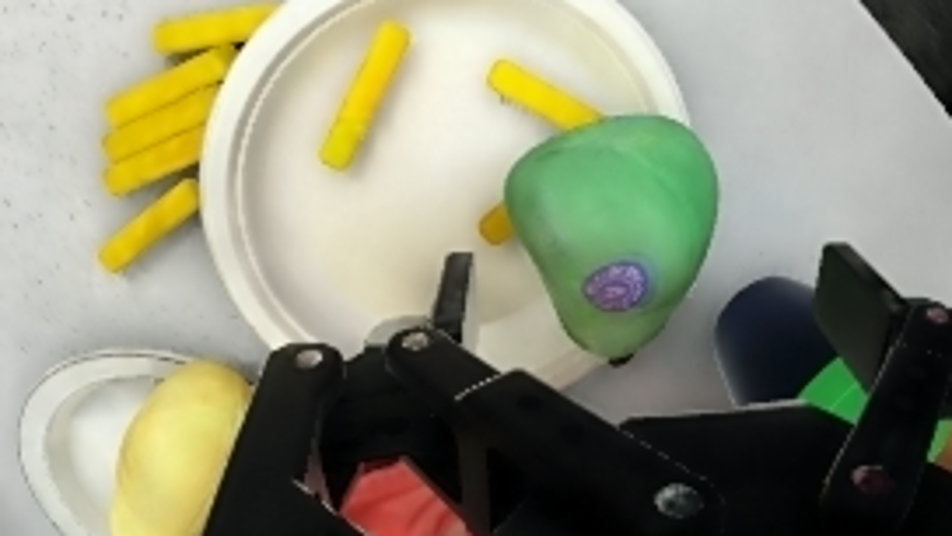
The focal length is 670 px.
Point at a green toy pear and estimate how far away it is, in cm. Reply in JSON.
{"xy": [642, 208], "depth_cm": 18.5}
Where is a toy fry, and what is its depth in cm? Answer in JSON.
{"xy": [568, 110], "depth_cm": 23.1}
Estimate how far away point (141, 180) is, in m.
0.214
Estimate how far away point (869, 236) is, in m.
0.286
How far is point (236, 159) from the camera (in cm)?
21.4
